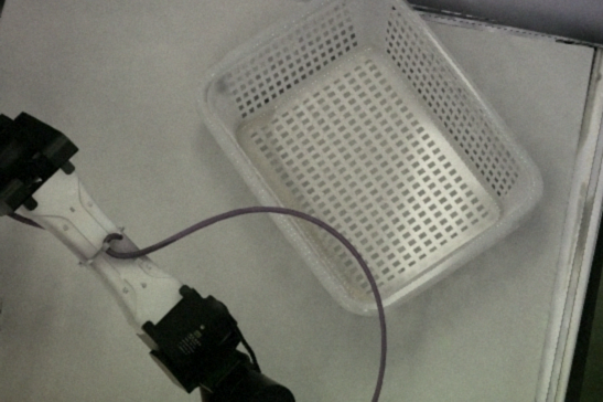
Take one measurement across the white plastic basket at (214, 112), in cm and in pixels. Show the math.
True size ≈ 35.6 cm
Edge pixels: (276, 21), (460, 267)
Size in the image = √((460 - 276)² + (267 - 21)²) = 307 px
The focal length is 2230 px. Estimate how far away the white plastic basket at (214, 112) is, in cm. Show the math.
Depth = focal length × true size / size in the image = 2230 × 35.6 / 307 = 258.6 cm
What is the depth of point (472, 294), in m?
2.50
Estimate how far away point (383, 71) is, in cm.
260.3
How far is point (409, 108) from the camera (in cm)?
258.4
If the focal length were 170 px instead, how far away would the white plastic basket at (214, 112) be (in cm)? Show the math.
Depth = focal length × true size / size in the image = 170 × 35.6 / 307 = 19.7 cm
